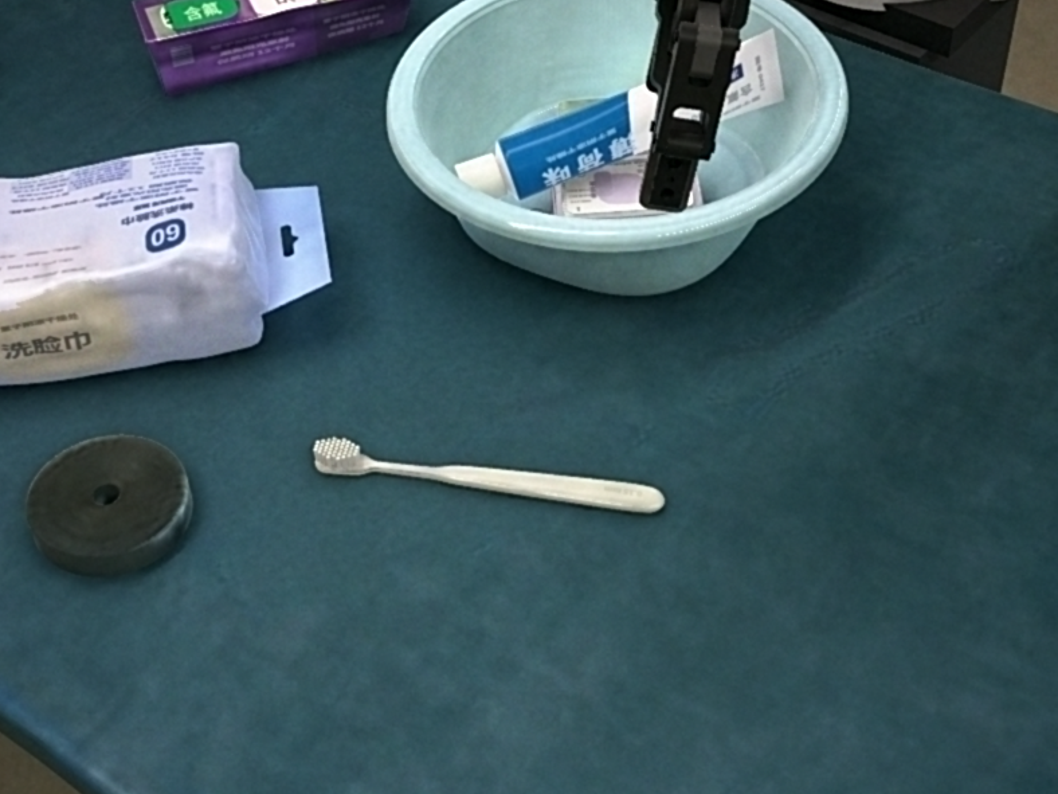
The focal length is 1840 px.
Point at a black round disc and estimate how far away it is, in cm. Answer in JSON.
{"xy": [112, 496], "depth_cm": 99.3}
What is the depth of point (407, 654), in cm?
91.4
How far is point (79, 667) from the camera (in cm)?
92.9
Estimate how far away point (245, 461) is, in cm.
101.1
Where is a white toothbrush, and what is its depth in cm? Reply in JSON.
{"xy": [340, 452], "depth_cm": 98.9}
